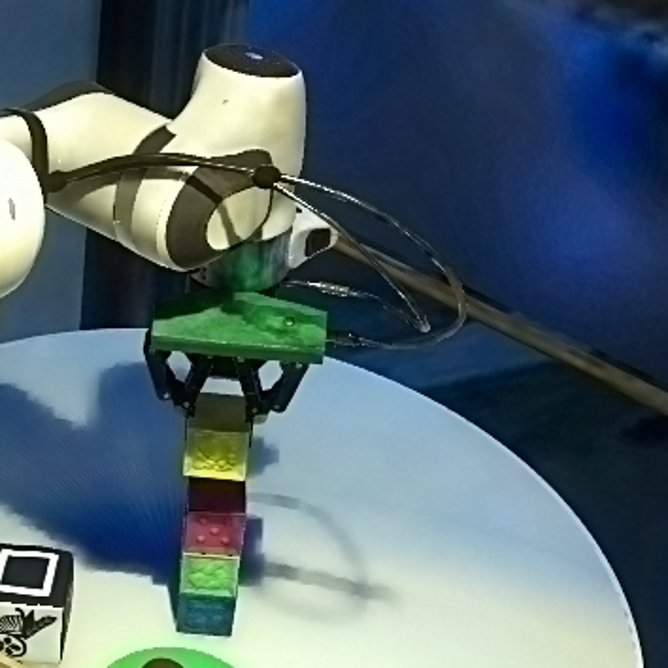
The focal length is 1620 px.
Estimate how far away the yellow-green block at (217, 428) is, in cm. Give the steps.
Actual size ≈ 7.5 cm
Edges: (213, 479), (221, 394)
Apparent size = √((221 − 213)² + (479 − 394)²) = 85 px
Distance = focal length × actual size / apparent size = 1620 × 7.5 / 85 = 142.9 cm
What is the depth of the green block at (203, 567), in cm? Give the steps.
Actual size ≈ 5.5 cm
Edges: (179, 565), (237, 570)
Apparent size = √((237 − 179)² + (570 − 565)²) = 58 px
Distance = focal length × actual size / apparent size = 1620 × 5.5 / 58 = 153.6 cm
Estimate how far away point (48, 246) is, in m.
2.427
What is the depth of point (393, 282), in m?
1.103
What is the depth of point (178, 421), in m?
1.835
